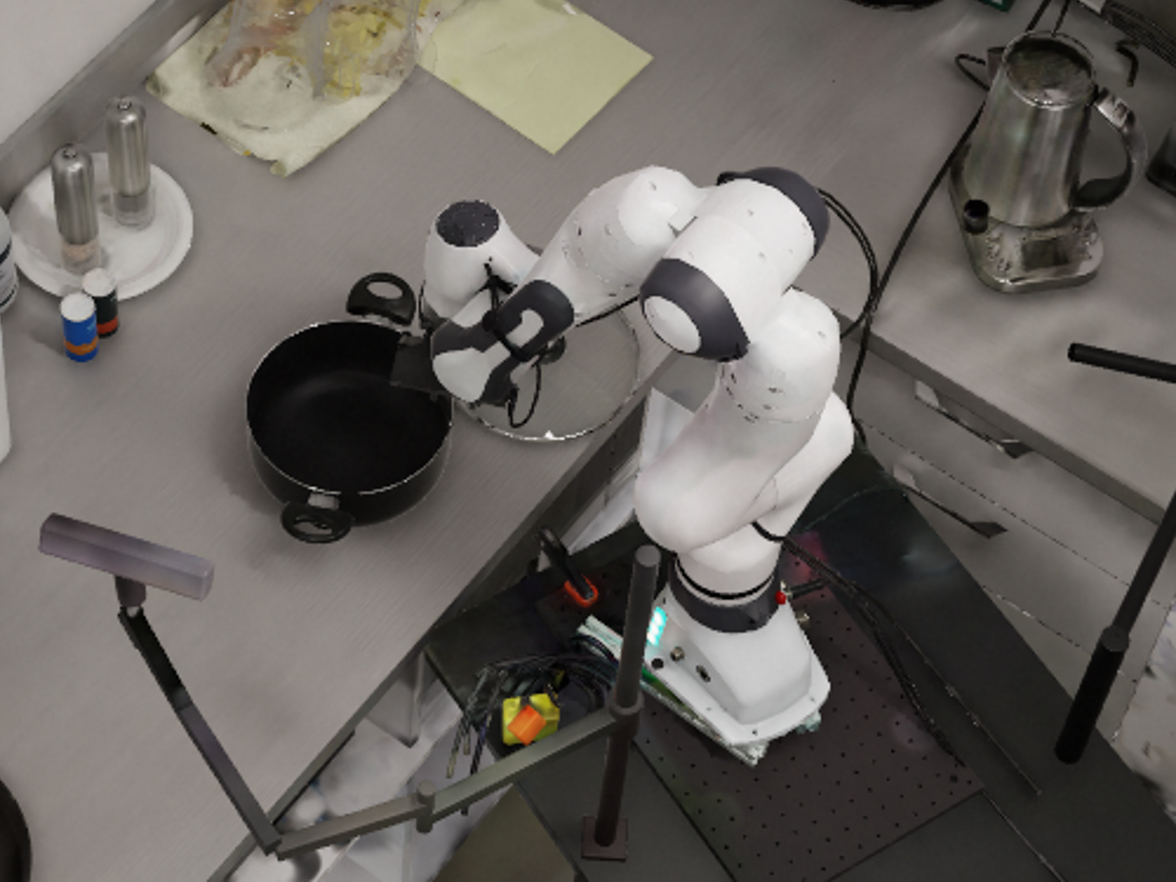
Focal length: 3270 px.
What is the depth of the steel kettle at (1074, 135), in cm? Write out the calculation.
True size: about 20.9 cm
Edge pixels: (978, 118), (1147, 149)
Size in pixels = sqrt((1147 - 978)^2 + (149 - 118)^2) = 172 px
Distance = focal length * true size / size in pixels = 3270 * 20.9 / 172 = 397.3 cm
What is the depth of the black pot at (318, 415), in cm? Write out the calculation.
True size: about 25.8 cm
Edge pixels: (312, 324), (387, 521)
Size in pixels = sqrt((387 - 312)^2 + (521 - 324)^2) = 211 px
Distance = focal length * true size / size in pixels = 3270 * 25.8 / 211 = 399.8 cm
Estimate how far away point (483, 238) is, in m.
3.451
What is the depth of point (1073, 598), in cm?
420.7
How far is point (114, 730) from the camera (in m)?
3.656
